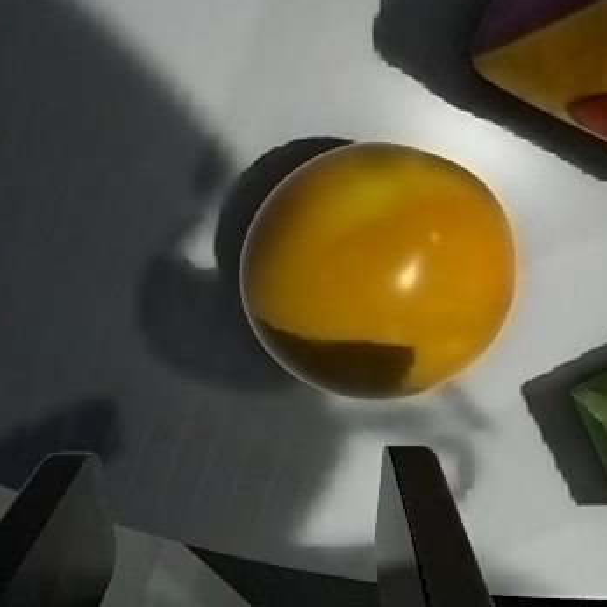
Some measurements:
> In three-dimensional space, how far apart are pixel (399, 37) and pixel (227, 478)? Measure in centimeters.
14.1
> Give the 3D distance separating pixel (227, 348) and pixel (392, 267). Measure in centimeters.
7.8
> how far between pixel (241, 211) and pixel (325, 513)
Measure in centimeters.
10.8
